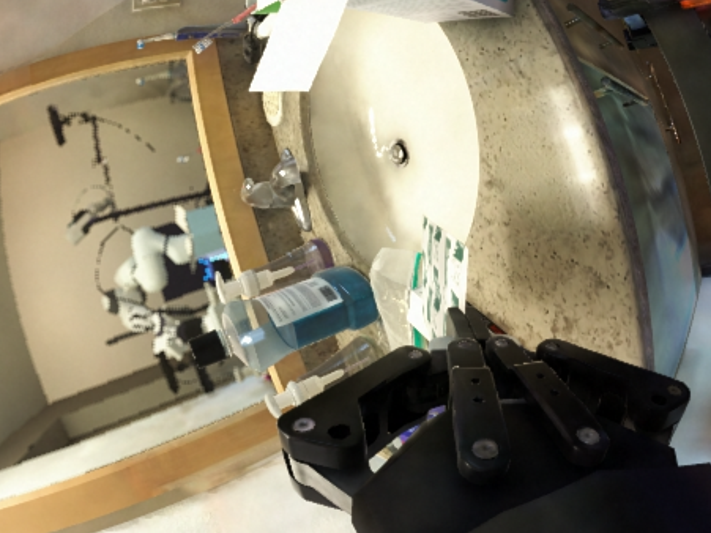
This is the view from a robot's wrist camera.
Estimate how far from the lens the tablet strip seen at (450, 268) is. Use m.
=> 0.174 m
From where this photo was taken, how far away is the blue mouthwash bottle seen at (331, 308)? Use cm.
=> 47.5 cm
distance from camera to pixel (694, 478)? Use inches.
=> 1.1 in
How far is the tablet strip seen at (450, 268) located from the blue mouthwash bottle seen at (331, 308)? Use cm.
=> 31.6 cm
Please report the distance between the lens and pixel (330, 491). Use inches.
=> 3.0 in
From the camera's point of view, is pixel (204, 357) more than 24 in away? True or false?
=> False
